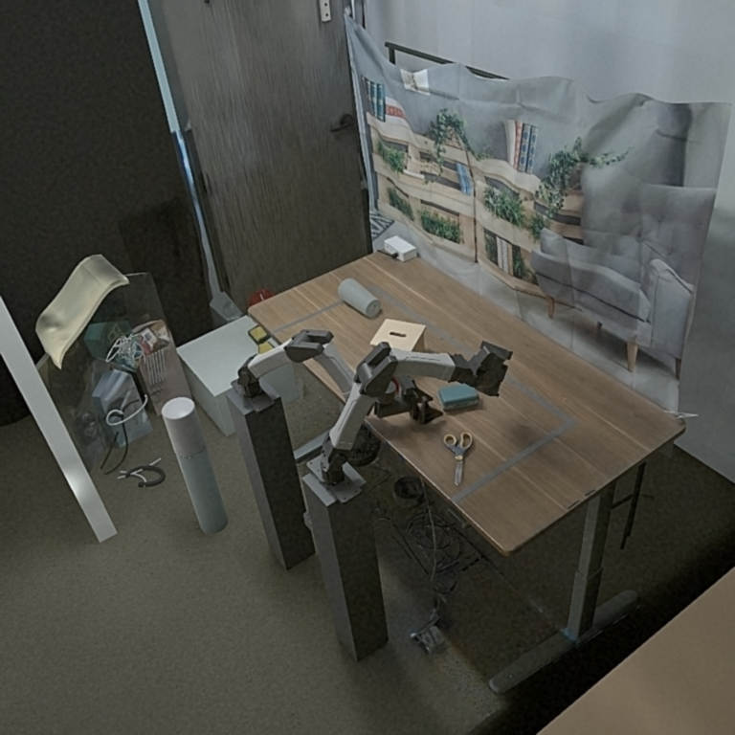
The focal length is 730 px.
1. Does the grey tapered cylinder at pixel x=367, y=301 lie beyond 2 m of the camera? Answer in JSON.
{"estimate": true}
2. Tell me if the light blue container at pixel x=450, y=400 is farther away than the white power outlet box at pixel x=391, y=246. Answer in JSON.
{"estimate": false}
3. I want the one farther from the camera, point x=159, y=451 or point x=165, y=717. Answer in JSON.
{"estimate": "point x=159, y=451"}
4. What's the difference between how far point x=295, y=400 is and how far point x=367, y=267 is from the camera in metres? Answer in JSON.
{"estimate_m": 0.72}
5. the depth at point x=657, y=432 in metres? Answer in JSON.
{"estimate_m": 2.18}
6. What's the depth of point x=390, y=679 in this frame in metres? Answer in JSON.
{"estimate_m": 2.58}
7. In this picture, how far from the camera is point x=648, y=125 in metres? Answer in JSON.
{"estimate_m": 1.86}
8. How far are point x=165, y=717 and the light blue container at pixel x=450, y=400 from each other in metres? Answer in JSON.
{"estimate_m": 1.49}
